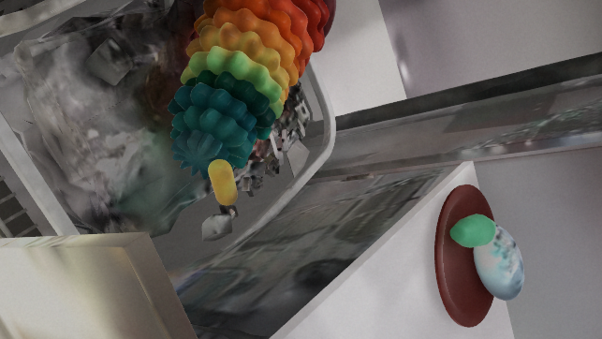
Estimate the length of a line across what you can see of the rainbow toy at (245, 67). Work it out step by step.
True size ≈ 11.2 cm
Edges: (189, 44), (289, 86)
Size in the image = √((289 - 189)² + (86 - 44)²) = 108 px
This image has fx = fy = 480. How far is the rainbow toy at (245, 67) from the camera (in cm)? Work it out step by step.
Distance = focal length · true size / size in the image = 480 · 11.2 / 108 = 49.8 cm
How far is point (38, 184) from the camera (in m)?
0.41
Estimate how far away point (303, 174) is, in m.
0.65
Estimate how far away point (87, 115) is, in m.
0.46
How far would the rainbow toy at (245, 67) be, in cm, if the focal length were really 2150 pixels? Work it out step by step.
Distance = focal length · true size / size in the image = 2150 · 11.2 / 108 = 223.0 cm
